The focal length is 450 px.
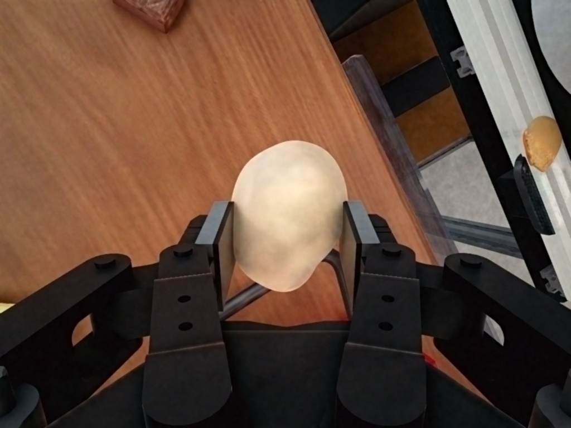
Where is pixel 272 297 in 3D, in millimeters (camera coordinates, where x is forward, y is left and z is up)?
(274, 8, -51)

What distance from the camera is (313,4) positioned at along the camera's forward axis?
23.14 inches

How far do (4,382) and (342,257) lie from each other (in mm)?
104

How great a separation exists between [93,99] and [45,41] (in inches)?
1.42

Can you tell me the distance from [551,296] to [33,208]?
0.371 metres

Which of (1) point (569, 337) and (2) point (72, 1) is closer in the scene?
(1) point (569, 337)

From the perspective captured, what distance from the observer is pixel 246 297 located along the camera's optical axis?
0.743 feet

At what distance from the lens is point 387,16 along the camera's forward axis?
2.580 feet

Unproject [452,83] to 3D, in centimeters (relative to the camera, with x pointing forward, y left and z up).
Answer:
(32.2, -12.0, 9.4)

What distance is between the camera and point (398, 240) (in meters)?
0.289

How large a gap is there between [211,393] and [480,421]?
0.131ft

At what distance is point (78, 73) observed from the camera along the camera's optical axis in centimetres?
23.6

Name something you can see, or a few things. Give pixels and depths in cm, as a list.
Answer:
- potato (281, 186): 14.8 cm

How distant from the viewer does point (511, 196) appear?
12.85 inches

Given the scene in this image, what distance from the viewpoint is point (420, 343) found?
0.074 metres

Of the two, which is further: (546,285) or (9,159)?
(546,285)

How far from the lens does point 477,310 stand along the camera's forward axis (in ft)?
0.352

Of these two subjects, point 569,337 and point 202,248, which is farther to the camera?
point 202,248
